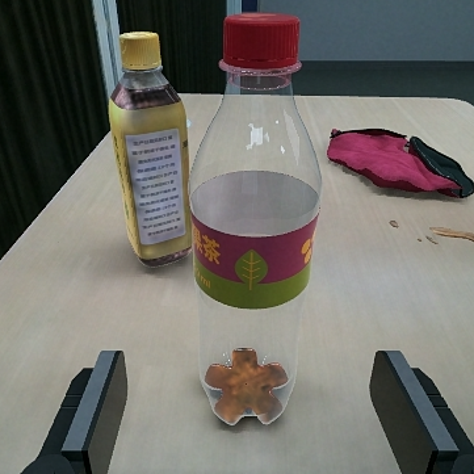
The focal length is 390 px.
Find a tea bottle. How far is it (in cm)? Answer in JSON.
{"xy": [158, 230], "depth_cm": 35.6}
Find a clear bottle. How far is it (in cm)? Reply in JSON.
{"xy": [238, 281], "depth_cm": 18.0}
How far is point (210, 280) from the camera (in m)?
0.189
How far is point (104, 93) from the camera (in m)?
0.881
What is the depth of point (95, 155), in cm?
60.2
